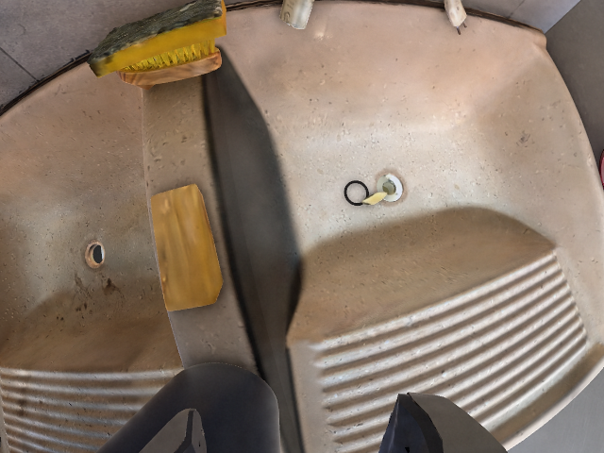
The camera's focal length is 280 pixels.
(1) Report the depth value at the yellow-brown rectangular block at (194, 243). No need to be exact.
Solution: 21 cm
(2) Ranking the spot at (555, 58) and the spot at (195, 85) by distance from the camera, which comes out farther?
Solution: the spot at (555, 58)
(3) Let me know the depth of the spot at (591, 329). No need to be exact.
Solution: 28 cm
(4) Where along the depth axis is the spot at (123, 394), counting from the camera? No need to be exact.
Solution: 28 cm
(5) What distance separates the spot at (157, 92) from the camera? No need to be exact.
Solution: 24 cm
